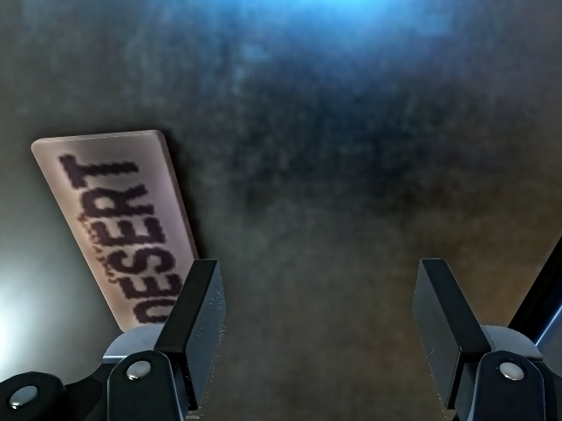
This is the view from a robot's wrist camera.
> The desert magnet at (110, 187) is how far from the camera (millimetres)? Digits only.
137
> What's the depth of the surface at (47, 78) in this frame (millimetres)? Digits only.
128
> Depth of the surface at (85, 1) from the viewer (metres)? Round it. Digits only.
0.12
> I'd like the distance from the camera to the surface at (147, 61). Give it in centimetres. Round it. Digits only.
12
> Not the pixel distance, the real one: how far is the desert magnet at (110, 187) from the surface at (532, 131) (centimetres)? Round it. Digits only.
14
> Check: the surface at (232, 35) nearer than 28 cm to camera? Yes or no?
Yes
